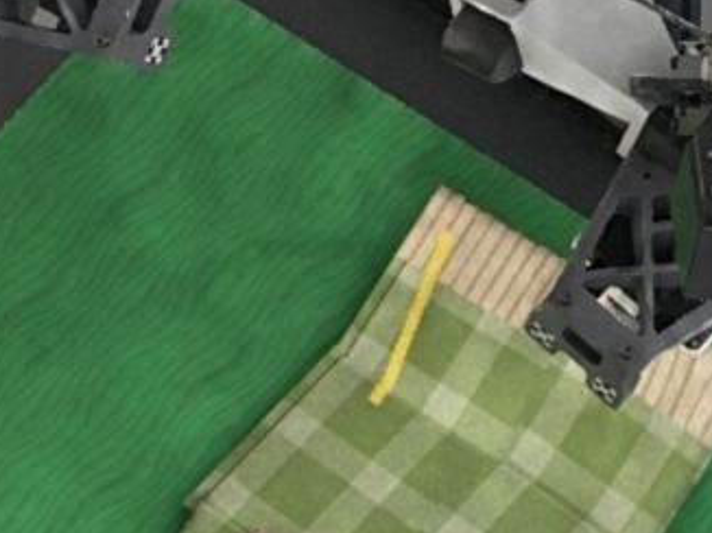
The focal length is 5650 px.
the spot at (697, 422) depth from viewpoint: 2.2m.
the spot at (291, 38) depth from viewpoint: 2.3m.
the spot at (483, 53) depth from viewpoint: 2.0m.
